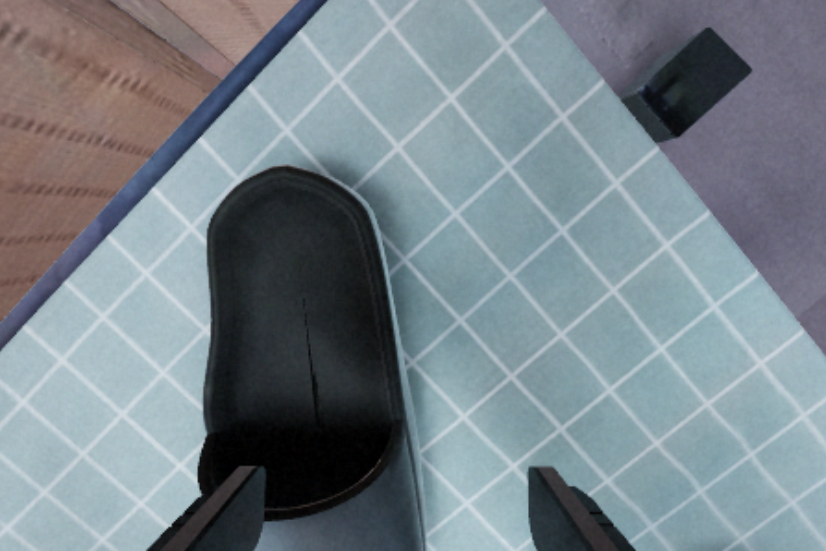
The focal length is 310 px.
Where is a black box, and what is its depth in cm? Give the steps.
Position in the image: (677, 85)
Edge pixels: (659, 56), (707, 110)
Apparent size = sqrt((707 - 659)**2 + (110 - 56)**2) = 72 px
True size ~ 18.4 cm
Depth = focal length * true size / apparent size = 310 * 18.4 / 72 = 79.2 cm
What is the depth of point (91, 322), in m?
0.18
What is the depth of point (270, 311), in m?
0.16
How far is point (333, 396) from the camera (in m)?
0.17
